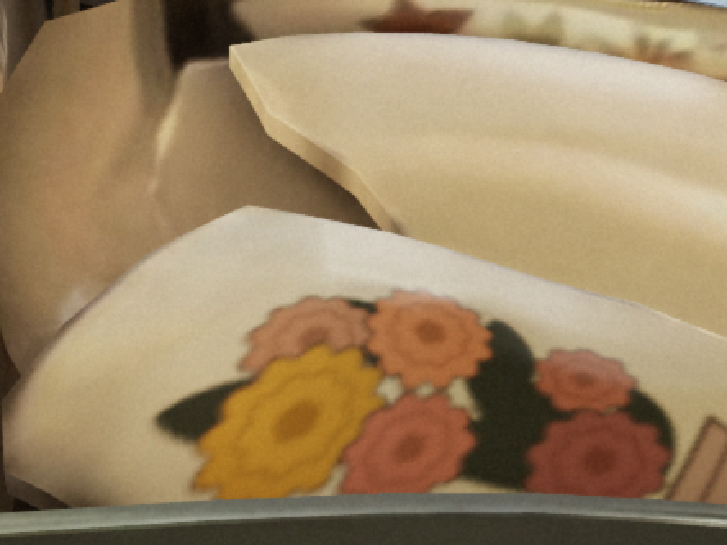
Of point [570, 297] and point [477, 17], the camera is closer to point [570, 297].
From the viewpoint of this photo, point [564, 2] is 34.0 cm away.
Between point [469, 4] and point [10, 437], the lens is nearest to point [10, 437].
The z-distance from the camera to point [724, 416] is 24.8 cm.
